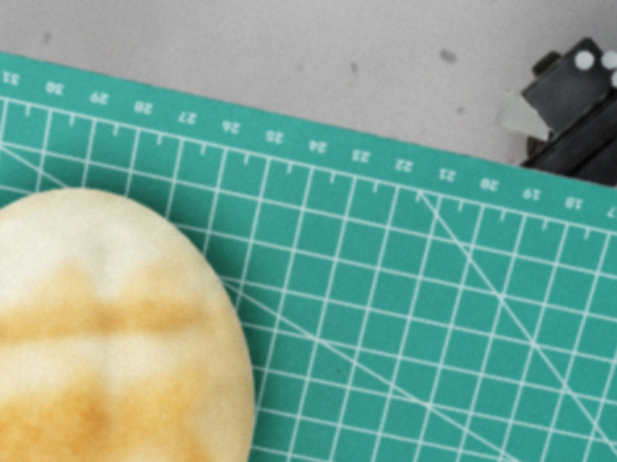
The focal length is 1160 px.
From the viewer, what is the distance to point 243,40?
102.2cm

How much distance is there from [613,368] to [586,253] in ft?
0.096

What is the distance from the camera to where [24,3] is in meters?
1.016

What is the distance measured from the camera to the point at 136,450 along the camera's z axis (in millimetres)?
233

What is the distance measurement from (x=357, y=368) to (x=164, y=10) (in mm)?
787

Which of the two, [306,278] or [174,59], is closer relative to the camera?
[306,278]

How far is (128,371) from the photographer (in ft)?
0.763

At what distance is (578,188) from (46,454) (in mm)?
130

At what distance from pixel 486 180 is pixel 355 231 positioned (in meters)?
0.032

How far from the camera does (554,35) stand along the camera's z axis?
102.1 cm

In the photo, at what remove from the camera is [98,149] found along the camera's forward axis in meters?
0.263

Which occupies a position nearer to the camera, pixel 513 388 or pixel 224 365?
pixel 224 365

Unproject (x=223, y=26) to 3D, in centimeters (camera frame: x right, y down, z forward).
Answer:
(-7.4, -17.9, 102.0)

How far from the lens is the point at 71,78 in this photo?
0.852 feet

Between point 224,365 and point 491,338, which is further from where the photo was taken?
point 491,338

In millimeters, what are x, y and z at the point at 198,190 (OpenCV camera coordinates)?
(-25, -9, 265)

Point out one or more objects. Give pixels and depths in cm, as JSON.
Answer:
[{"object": "round bun", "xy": [65, 409], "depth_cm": 22.7}]

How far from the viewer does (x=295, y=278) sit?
0.270m
